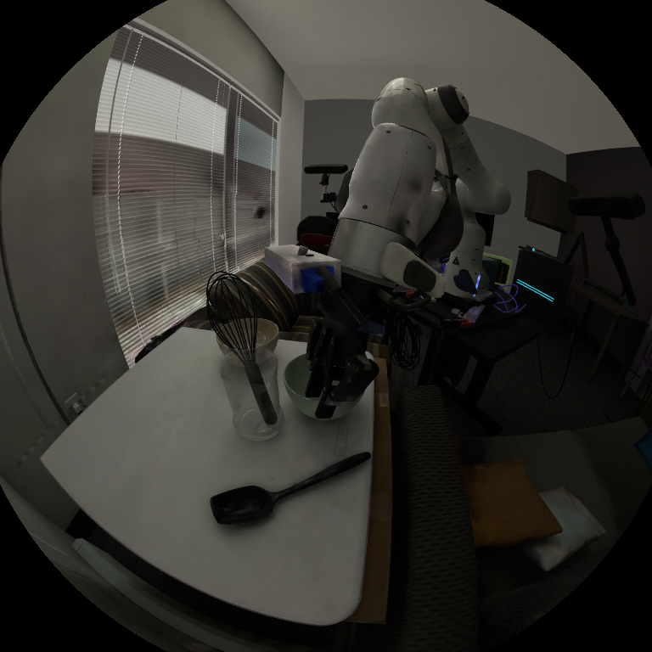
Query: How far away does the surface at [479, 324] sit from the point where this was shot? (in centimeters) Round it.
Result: 64
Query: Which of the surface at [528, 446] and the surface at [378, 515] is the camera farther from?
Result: surface at [528, 446]
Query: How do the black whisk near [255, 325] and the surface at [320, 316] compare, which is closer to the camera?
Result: black whisk near [255, 325]
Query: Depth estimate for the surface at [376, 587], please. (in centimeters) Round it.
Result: 19
